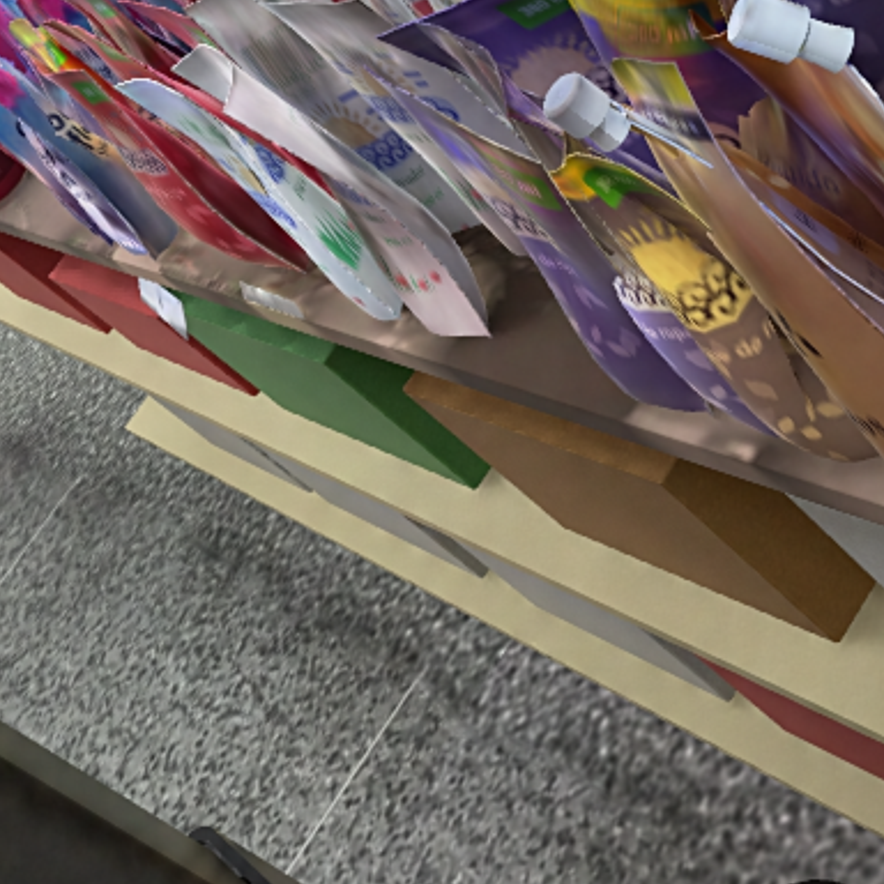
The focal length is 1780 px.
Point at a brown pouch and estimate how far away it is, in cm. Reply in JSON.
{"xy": [866, 369], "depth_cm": 57.1}
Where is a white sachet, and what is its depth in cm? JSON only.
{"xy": [252, 164], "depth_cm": 90.6}
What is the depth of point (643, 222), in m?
0.61
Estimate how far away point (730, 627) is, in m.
1.19
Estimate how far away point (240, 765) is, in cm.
229.4
